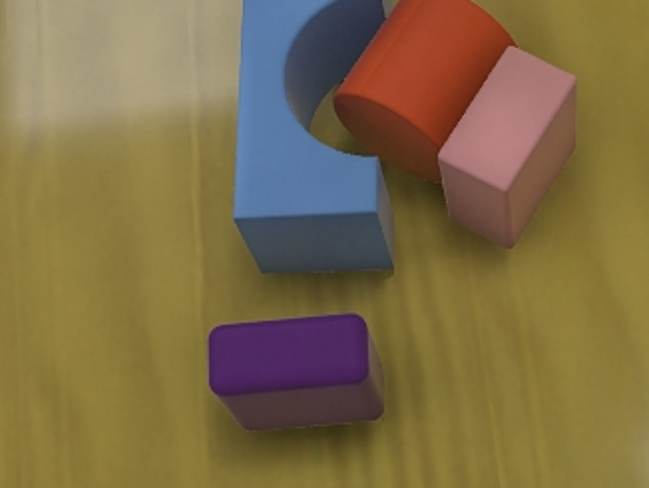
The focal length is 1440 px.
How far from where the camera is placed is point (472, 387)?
0.28m

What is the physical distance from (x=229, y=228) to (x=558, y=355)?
0.07 metres

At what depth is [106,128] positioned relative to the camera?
322mm

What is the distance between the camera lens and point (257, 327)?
0.872 ft

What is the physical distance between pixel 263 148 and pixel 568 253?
2.59 inches

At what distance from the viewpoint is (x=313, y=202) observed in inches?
10.81

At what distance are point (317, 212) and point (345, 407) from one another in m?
0.04

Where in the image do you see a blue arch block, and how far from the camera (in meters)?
(275, 172), 0.278 meters

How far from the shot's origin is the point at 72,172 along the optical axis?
319 mm

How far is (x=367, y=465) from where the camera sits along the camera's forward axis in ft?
0.93

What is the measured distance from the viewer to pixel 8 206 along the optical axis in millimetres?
318

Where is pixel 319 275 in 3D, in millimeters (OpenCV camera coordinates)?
(-1, 7, 300)

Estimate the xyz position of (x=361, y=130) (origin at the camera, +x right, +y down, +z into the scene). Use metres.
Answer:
(0.008, -0.023, 0.299)

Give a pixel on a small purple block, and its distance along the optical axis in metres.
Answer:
(263,393), 0.264 metres

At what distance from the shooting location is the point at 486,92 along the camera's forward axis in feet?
0.91

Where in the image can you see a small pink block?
(494, 142)
